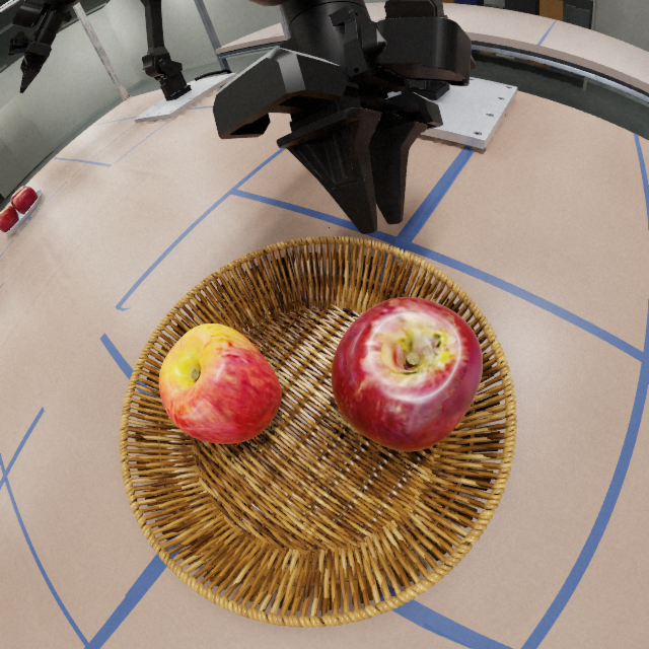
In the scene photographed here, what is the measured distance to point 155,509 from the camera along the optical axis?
17.0 cm

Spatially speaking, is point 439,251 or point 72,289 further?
point 72,289

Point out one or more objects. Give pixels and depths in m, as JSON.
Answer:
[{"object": "dark red apple", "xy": [432, 361], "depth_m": 0.142}, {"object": "small red yellow apple", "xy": [214, 357], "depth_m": 0.165}, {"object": "brown wicker basket", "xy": [318, 485], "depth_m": 0.191}]

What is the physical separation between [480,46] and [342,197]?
1183mm

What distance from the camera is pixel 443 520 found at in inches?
5.70

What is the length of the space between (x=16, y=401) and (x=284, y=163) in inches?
19.17

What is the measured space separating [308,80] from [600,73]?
1209mm

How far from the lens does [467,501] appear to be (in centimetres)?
14.3

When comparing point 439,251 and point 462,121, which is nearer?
point 439,251

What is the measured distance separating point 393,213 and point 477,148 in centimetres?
23.5

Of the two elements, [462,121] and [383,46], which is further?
[462,121]

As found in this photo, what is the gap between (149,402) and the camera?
219 mm

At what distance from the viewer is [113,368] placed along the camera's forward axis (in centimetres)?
28.6

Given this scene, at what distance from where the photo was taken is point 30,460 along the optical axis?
9.81 inches

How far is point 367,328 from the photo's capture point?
15.0cm

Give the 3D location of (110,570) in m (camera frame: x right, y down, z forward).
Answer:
(-0.177, 0.203, 0.181)

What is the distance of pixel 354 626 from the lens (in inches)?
5.65

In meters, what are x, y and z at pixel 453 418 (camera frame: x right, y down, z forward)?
(0.056, 0.041, 0.134)
